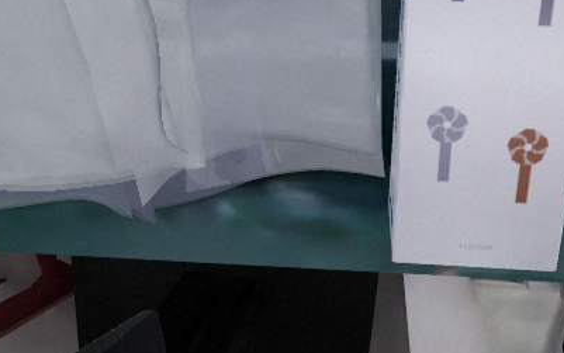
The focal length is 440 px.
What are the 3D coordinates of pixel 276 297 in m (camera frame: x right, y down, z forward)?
(-0.005, 0.237, 0.891)

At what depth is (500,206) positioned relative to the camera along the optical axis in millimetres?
173

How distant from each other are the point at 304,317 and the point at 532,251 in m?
0.761

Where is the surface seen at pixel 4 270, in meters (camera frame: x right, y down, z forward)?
(-0.717, 0.244, 1.298)

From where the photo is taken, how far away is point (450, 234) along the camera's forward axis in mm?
181

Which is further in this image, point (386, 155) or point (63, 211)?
point (63, 211)

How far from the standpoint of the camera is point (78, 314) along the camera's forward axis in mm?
987

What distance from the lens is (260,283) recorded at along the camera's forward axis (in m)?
0.887

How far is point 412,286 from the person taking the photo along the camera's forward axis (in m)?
1.087

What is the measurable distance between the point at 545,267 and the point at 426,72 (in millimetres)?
100

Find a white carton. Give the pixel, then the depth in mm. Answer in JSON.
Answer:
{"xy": [485, 17], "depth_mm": 151}

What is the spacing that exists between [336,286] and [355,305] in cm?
5.6

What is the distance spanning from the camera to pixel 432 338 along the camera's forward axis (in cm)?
112.6

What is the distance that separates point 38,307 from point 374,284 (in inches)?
27.79

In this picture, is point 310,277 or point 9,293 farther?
point 9,293

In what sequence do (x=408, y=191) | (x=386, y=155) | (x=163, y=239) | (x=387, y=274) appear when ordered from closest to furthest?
(x=408, y=191)
(x=386, y=155)
(x=163, y=239)
(x=387, y=274)

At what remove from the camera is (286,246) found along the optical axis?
0.280m

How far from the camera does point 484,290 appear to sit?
1.053m
